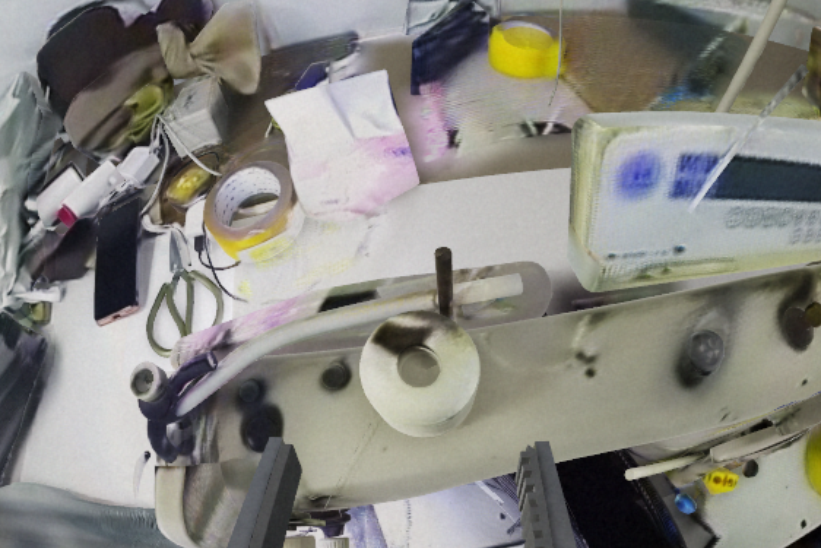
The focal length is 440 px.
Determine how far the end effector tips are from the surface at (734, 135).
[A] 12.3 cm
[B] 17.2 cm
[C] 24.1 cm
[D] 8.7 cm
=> B
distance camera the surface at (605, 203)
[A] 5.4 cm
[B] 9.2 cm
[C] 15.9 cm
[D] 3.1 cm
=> C
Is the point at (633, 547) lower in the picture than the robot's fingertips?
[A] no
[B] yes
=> B
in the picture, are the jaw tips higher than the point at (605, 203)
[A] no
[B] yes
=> A
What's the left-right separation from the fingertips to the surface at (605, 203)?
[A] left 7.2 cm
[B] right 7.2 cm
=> B
